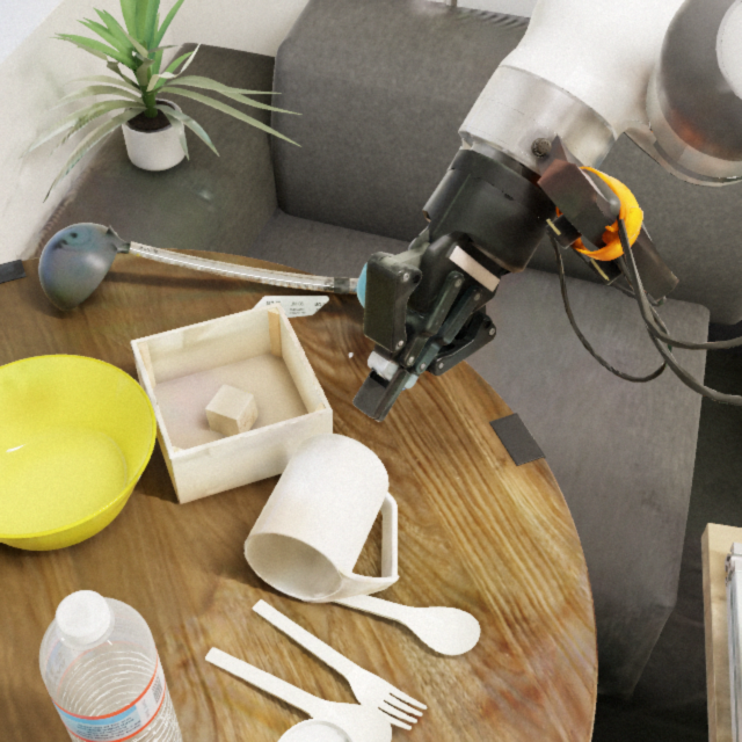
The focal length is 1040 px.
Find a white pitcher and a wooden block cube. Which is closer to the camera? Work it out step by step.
White pitcher: pixel (311, 492), depth ≈ 74.4 cm
Wooden block cube: pixel (234, 415), depth ≈ 84.8 cm
Compare the depths: 74.4 < 84.8
Closer to the camera: white pitcher
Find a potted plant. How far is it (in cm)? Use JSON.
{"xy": [146, 132], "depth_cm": 177.9}
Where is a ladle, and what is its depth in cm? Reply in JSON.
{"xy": [71, 260], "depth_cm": 92.6}
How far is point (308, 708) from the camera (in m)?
0.71
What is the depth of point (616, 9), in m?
0.61
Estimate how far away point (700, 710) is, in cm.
179.0
